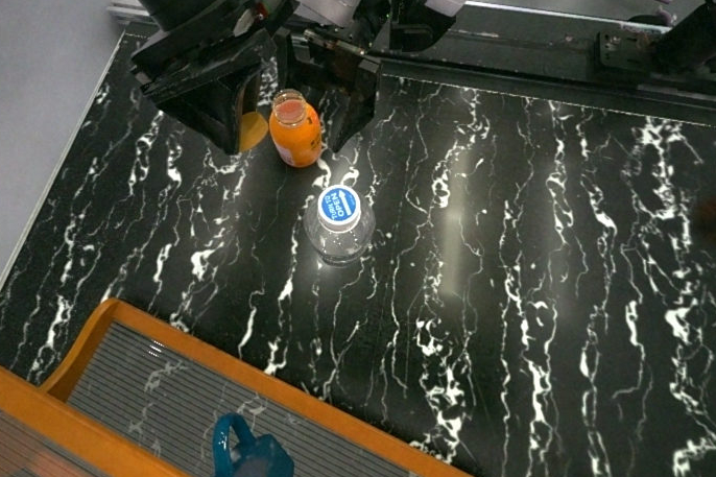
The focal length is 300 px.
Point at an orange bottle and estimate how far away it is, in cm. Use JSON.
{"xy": [291, 118], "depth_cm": 34.6}
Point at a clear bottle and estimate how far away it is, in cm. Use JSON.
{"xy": [328, 248], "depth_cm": 24.3}
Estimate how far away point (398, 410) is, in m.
0.357
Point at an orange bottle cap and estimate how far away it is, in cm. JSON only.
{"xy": [256, 132], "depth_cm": 26.2}
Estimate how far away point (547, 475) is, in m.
0.334
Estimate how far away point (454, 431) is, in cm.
34.9
